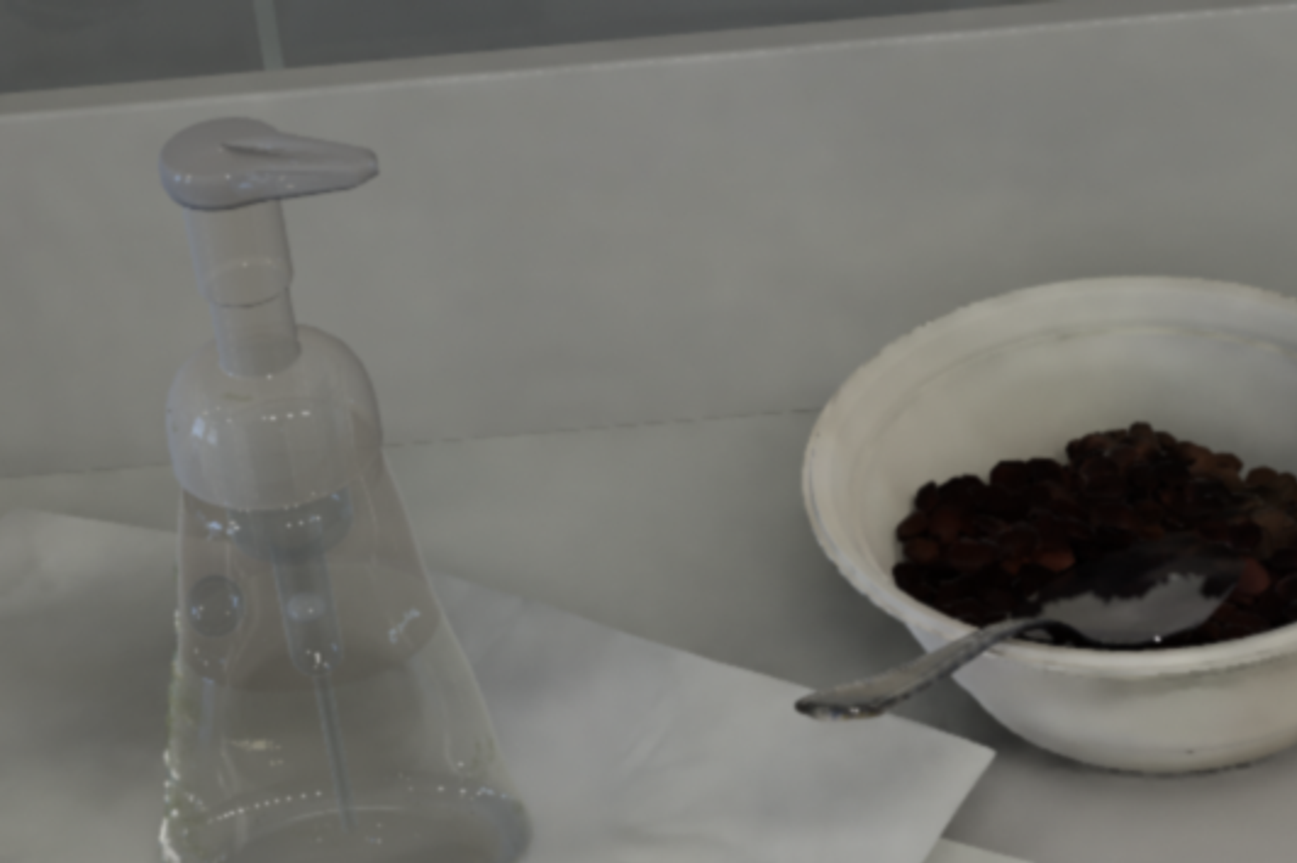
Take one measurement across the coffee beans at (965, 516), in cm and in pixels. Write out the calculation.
Actual size ≈ 3.7 cm
Endpoints: (910, 511), (1067, 527)
Size in pixels = √((1067 − 910)² + (527 − 511)²) = 158 px
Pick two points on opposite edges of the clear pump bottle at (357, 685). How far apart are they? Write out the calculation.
Actual size ≈ 6.6 cm
Endpoints: (166, 722), (467, 664)
Size in pixels = √((467 − 166)² + (722 − 664)²) = 307 px
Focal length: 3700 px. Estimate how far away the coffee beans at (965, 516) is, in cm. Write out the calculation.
Depth = focal length × actual size ÷ size in pixels = 3700 × 3.7 ÷ 158 = 86.6 cm
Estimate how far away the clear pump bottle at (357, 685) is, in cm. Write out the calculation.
Depth = focal length × actual size ÷ size in pixels = 3700 × 6.6 ÷ 307 = 79.5 cm
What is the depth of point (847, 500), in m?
0.852
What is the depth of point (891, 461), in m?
0.880
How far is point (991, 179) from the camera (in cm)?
93.7
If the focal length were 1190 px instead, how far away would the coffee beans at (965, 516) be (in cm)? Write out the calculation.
Depth = focal length × actual size ÷ size in pixels = 1190 × 3.7 ÷ 158 = 27.9 cm
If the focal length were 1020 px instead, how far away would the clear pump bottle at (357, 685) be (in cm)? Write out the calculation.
Depth = focal length × actual size ÷ size in pixels = 1020 × 6.6 ÷ 307 = 21.9 cm
